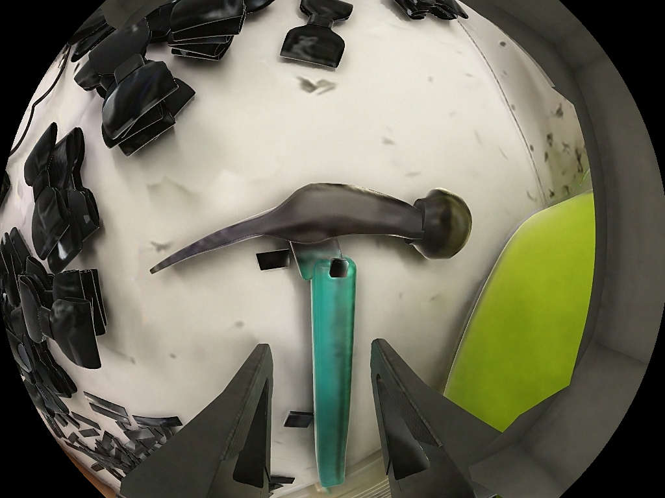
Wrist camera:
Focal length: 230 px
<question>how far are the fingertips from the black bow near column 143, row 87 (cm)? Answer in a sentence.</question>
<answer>The black bow near column 143, row 87 sits 12.7 cm from the gripper's fingertips.</answer>
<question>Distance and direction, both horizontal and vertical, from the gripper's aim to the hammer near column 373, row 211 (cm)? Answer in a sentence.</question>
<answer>Centering the claw on the hammer means moving it 2.4 cm right and 5.4 cm up.</answer>
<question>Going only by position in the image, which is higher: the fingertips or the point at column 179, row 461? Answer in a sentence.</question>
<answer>In the image, the fingertips appear higher than the point at column 179, row 461.</answer>
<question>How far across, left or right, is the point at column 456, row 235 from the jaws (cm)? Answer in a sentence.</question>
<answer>The TCP must translate sideways to align with the point at column 456, row 235, by 6.3 cm right.</answer>
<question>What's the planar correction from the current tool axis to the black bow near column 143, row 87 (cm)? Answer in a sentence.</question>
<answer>The sideways and vertical offset from the gripper's axis to the black bow near column 143, row 87 is 6.0 cm left and 11.2 cm up.</answer>
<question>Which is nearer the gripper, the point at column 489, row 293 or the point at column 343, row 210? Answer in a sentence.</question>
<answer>In the comparison of the point at column 343, row 210 and the point at column 489, row 293, the gripper's nearest is the point at column 343, row 210.</answer>
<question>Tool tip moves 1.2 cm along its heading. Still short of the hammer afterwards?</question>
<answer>Yes</answer>
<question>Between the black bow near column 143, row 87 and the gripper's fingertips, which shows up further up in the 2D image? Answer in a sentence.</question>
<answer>In the 2D image, the black bow near column 143, row 87 appears further up.</answer>
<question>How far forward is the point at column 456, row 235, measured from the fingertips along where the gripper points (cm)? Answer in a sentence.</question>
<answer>The forward offset of the point at column 456, row 235 from the gripper's fingertips along the gripper's axis is 1.8 cm.</answer>
